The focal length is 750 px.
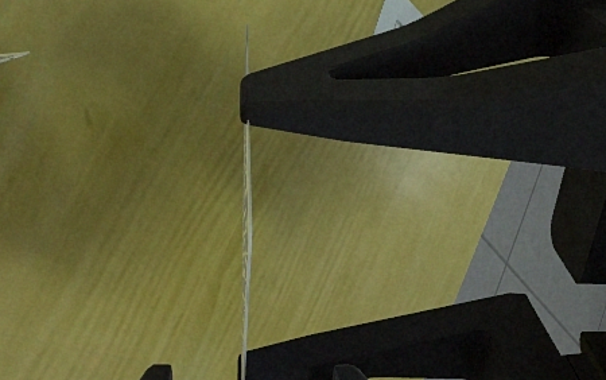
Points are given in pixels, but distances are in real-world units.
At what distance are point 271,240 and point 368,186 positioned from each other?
0.09 meters

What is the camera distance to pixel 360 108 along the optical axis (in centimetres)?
11.5

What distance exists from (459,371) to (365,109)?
9.5 cm

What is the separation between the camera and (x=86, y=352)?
12.65 inches

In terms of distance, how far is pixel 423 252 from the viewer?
20.29 inches

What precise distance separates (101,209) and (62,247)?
24mm

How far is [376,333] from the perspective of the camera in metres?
0.17

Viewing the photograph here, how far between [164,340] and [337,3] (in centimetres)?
20.7

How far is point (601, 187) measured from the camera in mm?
161

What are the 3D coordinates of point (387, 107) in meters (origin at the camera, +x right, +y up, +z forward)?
(0.012, 0.012, 0.113)

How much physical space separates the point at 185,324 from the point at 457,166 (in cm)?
25.2

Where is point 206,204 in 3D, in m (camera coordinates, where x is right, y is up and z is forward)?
(-0.047, -0.007, 0.366)

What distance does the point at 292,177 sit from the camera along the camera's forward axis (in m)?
0.41

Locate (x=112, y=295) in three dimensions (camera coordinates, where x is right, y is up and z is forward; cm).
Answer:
(-8.6, -4.8, 32.9)

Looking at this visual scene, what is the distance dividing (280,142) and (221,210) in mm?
53

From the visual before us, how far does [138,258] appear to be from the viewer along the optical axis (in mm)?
338

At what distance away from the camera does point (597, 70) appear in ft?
0.34

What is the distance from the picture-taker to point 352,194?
17.76 inches
